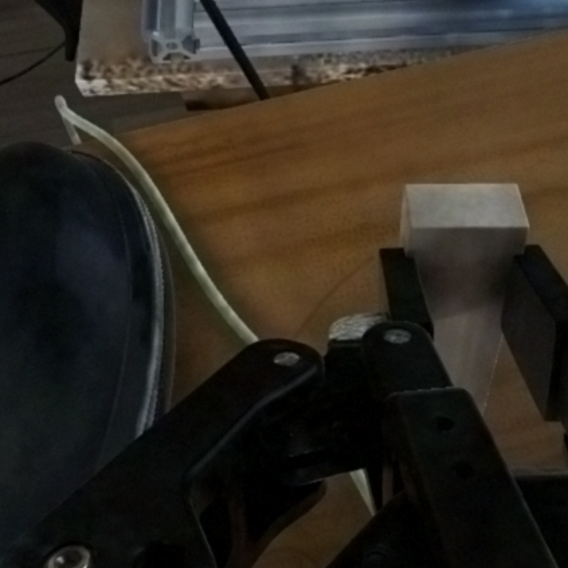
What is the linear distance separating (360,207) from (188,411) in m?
0.171

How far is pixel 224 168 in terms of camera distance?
278mm

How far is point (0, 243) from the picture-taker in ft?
0.639

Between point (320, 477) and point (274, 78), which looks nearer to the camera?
point (320, 477)

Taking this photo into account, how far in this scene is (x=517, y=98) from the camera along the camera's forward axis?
10.98 inches

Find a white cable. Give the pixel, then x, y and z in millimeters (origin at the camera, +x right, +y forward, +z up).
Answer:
(245, 330), at (-12, 242, -15)

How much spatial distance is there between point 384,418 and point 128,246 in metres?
0.122

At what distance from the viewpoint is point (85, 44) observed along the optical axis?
1.945 ft

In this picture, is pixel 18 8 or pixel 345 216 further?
pixel 18 8

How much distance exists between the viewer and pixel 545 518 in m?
0.088

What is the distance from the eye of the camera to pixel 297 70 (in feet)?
1.871

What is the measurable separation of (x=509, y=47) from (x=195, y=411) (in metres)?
0.232

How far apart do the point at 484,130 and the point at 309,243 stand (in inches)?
3.05

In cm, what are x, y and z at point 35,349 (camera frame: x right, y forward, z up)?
(-5.8, 18.1, -1.5)

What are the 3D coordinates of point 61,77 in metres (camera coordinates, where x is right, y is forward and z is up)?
(-0.419, 1.457, 0.390)

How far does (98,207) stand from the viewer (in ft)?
0.684

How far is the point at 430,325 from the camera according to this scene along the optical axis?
0.133 m

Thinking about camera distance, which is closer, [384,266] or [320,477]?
[320,477]
